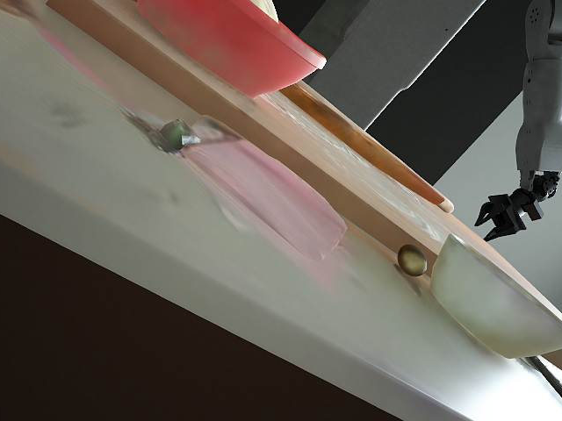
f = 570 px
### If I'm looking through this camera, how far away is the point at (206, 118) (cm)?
32.6

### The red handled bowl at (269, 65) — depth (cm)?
38.5

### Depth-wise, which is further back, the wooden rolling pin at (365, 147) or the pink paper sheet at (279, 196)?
wooden rolling pin

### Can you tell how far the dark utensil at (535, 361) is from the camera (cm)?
43.8

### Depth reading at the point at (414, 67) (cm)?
109.1

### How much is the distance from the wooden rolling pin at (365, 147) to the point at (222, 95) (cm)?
36.2

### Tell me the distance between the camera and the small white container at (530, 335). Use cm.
36.4

